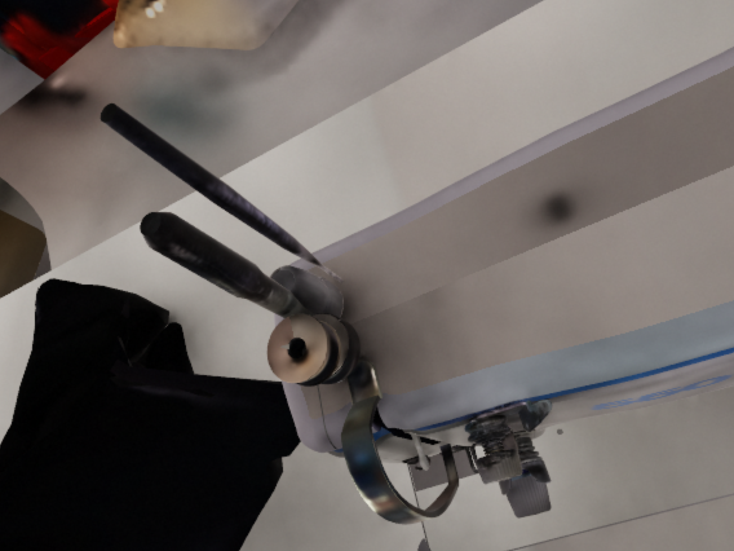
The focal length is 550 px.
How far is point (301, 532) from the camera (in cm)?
43.3
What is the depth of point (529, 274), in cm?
18.5
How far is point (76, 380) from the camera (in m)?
0.514
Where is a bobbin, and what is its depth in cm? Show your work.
Position in the image: (293, 370)
Opposite edges: (270, 335), (337, 366)
Size in the image = sqrt((337 - 270)**2 + (366 - 335)**2) = 74 px
Real size ~ 2.4 cm
Depth = focal length * real size / size in the image = 550 * 2.4 / 74 = 17.8 cm
